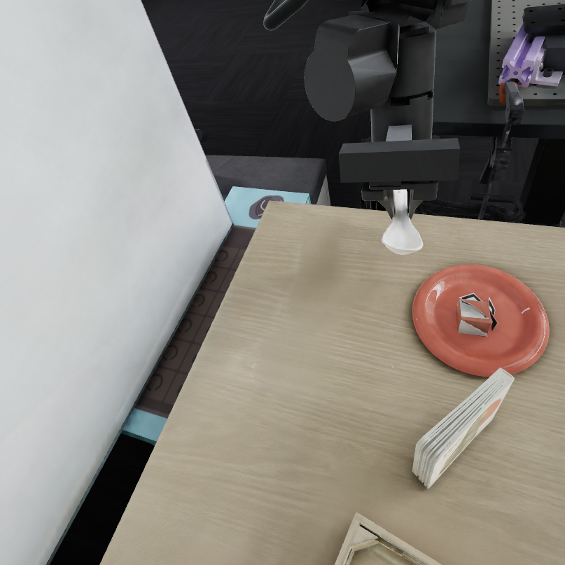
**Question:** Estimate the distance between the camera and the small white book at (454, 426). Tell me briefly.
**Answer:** It's roughly 320 mm from the lens.

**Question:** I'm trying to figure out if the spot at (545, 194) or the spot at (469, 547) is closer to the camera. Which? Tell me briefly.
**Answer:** Closer: the spot at (469, 547)

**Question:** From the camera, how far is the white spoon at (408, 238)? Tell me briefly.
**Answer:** It's about 475 mm away.

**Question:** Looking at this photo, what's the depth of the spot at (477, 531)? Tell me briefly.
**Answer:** Estimated at 368 mm.

